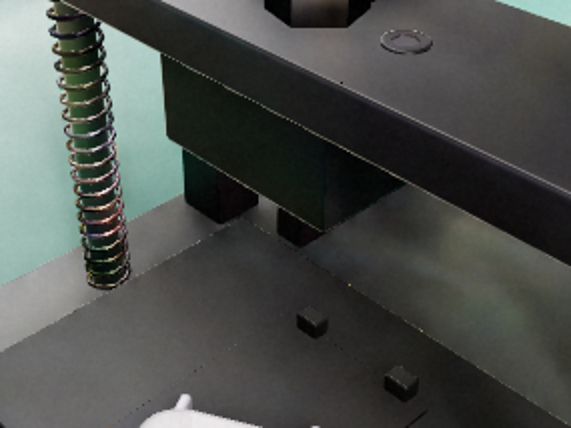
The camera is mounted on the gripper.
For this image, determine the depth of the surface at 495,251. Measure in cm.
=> The camera is 24.4 centimetres from the surface at 495,251.
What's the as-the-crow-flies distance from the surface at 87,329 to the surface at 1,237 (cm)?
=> They're about 8.7 centimetres apart.
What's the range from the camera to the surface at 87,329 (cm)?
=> About 20.2 centimetres.
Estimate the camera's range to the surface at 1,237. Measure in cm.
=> 27.6 centimetres or so.
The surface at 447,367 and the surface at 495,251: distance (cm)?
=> Looks like 5.8 centimetres.
